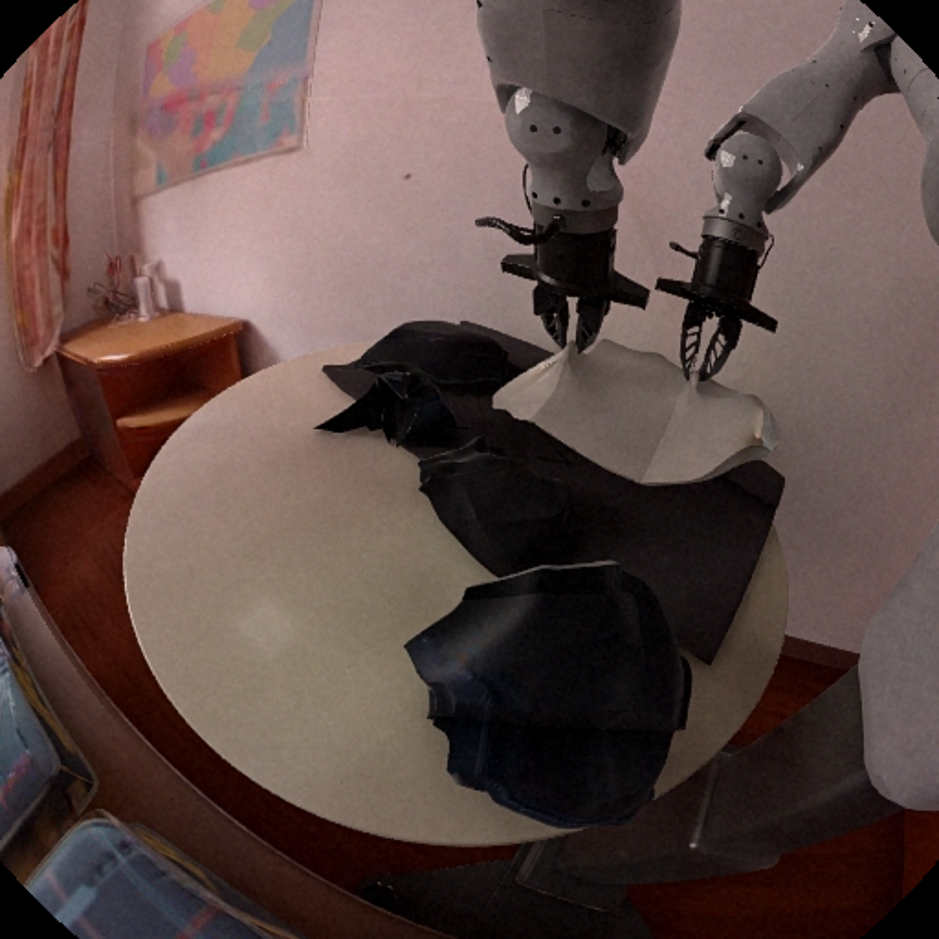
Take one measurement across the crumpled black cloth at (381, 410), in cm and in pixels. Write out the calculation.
Real size: about 7.3 cm
Opposite edges: (374, 385), (390, 443)
Size in the image = sqrt((390 - 374)^2 + (443 - 385)^2) = 60 px
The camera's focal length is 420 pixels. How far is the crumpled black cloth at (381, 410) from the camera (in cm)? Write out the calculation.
Depth = focal length * real size / size in the image = 420 * 7.3 / 60 = 51.1 cm
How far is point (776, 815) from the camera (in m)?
0.173
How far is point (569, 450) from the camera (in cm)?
51.3
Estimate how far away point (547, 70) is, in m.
0.149
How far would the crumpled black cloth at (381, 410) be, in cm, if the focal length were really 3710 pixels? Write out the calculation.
Depth = focal length * real size / size in the image = 3710 * 7.3 / 60 = 451.4 cm
